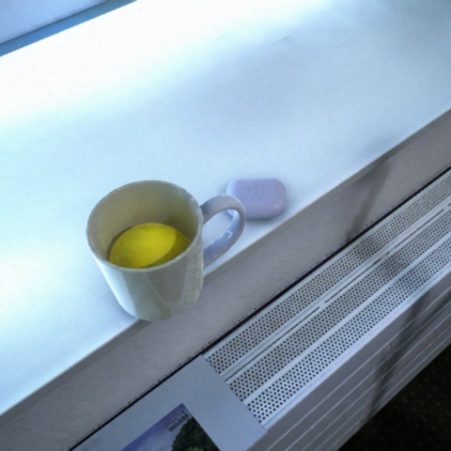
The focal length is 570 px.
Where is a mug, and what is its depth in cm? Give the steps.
Location: (113, 213)
Opposite edges: (115, 296), (187, 191)
Size in the image = sqrt((187 - 115)^2 + (296 - 191)^2) = 127 px
Physical size: about 10.5 cm
Distance from the camera = focal length * physical size / size in the image = 570 * 10.5 / 127 = 47.1 cm
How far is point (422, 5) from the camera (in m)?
0.84
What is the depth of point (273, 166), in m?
0.63
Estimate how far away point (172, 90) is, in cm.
71.1
